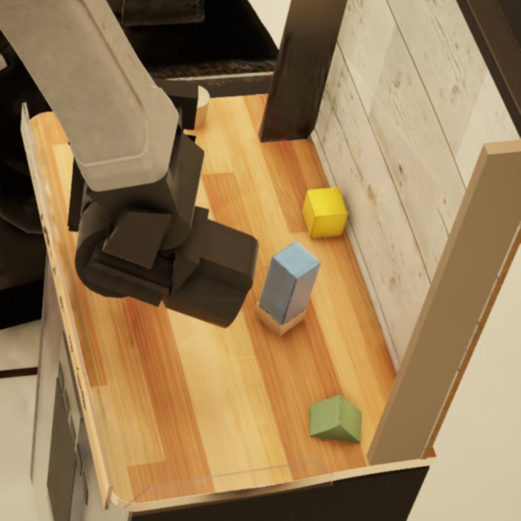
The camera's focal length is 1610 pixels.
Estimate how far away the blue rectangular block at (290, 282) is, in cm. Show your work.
Real size ~ 4.0 cm
Edges: (266, 275), (312, 290)
Size in the image = sqrt((312 - 266)**2 + (290 - 275)**2) = 48 px
Distance from the camera = focal length * real size / size in the image = 1610 * 4.0 / 48 = 134.2 cm
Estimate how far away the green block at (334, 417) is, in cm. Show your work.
Real size ~ 4.0 cm
Edges: (310, 416), (361, 419)
Size in the image = sqrt((361 - 310)**2 + (419 - 416)**2) = 51 px
Distance from the camera = focal length * real size / size in the image = 1610 * 4.0 / 51 = 126.3 cm
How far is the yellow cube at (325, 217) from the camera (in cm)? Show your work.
Real size ~ 4.1 cm
Edges: (322, 188), (327, 236)
Size in the image = sqrt((327 - 322)**2 + (236 - 188)**2) = 48 px
Distance from the camera = focal length * real size / size in the image = 1610 * 4.1 / 48 = 137.5 cm
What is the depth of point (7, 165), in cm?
163.8
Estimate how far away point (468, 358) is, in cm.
112.4
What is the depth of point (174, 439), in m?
1.209
